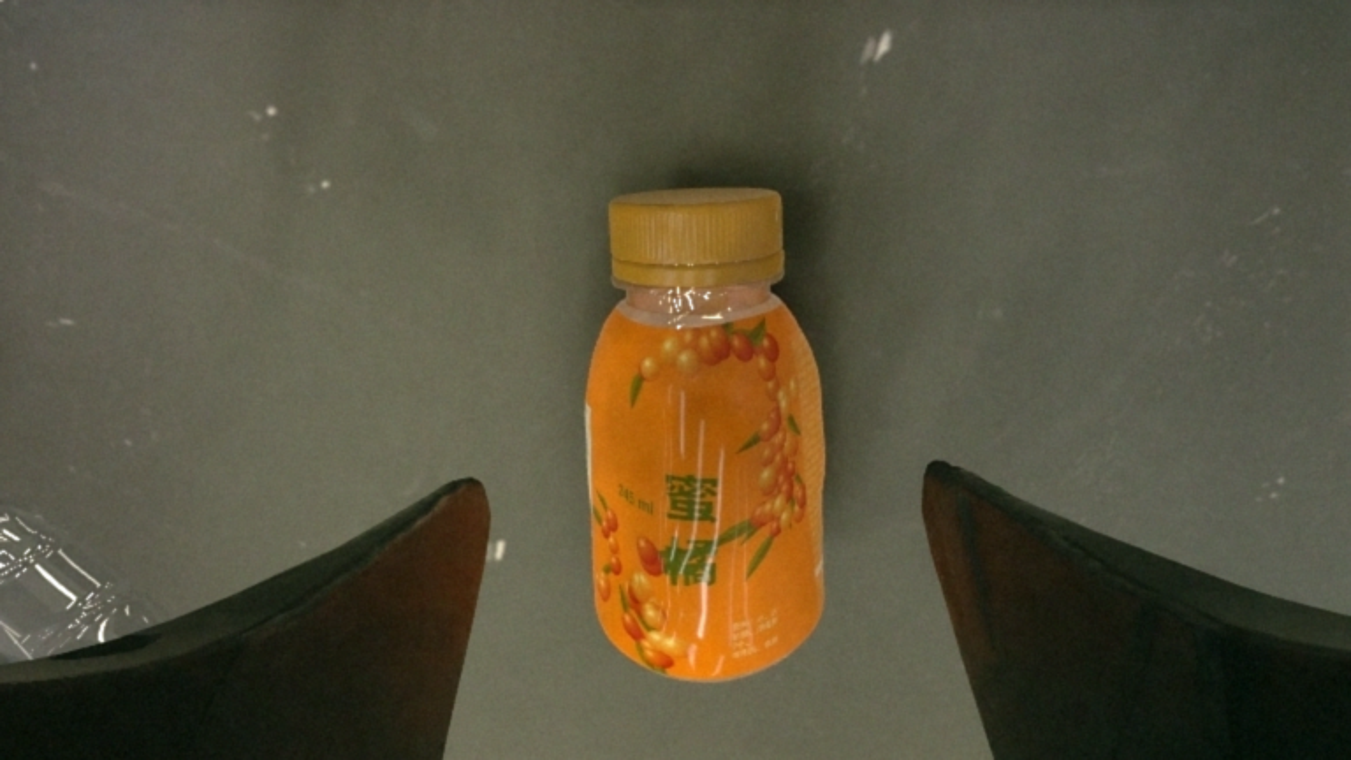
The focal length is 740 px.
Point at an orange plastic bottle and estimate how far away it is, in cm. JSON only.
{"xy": [743, 498], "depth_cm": 16.4}
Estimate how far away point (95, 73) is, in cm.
18.9
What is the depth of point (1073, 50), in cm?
18.1
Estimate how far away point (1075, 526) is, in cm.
10.2
